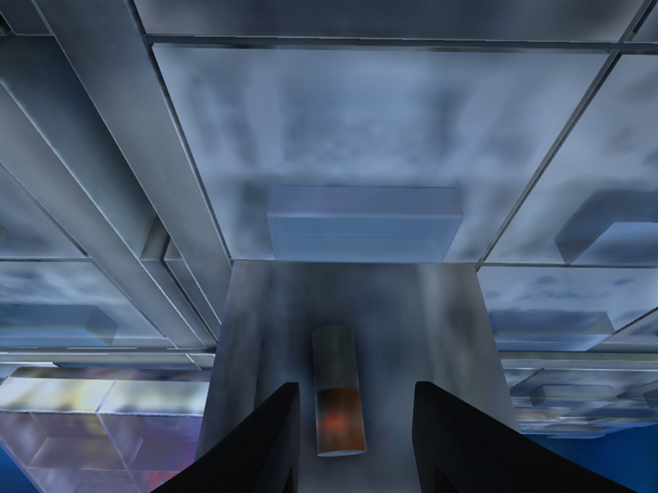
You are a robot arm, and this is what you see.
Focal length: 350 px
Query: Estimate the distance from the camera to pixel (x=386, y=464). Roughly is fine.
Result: Approx. 4 inches.
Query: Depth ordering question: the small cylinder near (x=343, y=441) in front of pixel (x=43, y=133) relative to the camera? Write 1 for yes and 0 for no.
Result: 0
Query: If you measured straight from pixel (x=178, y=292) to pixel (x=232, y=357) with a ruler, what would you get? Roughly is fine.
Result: Approx. 1 inch.
